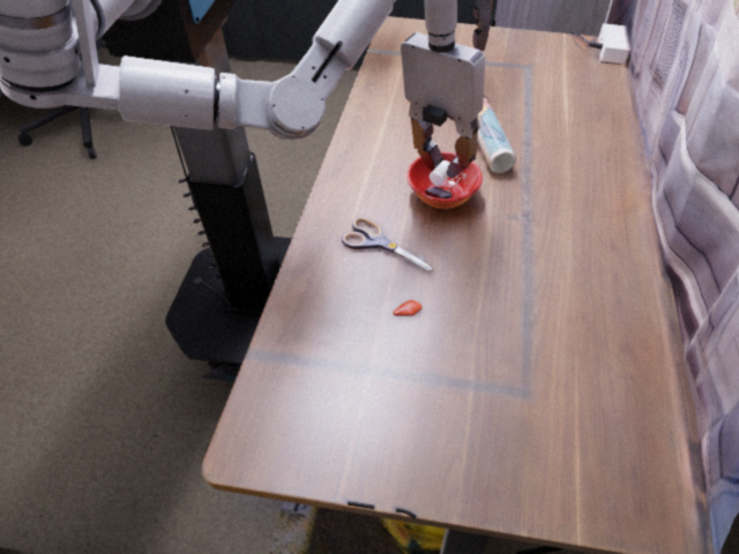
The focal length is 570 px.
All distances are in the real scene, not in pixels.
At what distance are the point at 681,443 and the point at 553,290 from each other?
13.40 inches

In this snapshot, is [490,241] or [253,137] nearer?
[490,241]

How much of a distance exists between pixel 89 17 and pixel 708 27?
3.410 ft

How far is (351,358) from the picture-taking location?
995mm

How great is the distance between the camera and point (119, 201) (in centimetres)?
256.3

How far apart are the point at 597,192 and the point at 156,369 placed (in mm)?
1534

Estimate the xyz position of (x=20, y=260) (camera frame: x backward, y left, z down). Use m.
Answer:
(-2.353, 1.385, -0.066)

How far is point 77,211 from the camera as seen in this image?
2.527 m

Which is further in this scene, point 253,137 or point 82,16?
point 253,137

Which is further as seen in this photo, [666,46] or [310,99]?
[666,46]

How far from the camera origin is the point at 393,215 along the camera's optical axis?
122.0 centimetres

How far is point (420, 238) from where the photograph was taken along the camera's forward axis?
3.853ft

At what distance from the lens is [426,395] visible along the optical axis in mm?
944

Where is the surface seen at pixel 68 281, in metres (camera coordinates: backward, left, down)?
(-2.276, 1.158, 0.016)

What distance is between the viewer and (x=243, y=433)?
0.913 m

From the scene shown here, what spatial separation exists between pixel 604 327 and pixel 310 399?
21.24 inches

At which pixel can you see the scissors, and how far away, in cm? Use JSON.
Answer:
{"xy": [375, 241], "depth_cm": 115.4}

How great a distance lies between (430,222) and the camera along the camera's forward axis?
120.4cm
